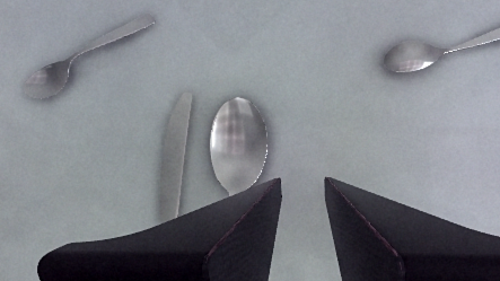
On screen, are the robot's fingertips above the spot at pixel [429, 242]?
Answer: yes
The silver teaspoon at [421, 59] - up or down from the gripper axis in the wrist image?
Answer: up
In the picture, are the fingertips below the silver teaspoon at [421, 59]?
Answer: yes
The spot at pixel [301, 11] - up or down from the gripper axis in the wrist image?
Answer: up
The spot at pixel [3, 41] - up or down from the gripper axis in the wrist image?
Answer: up
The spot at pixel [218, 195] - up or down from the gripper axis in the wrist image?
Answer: down
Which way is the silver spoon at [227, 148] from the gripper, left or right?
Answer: left
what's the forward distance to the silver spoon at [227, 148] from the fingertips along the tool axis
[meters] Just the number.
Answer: 0.068
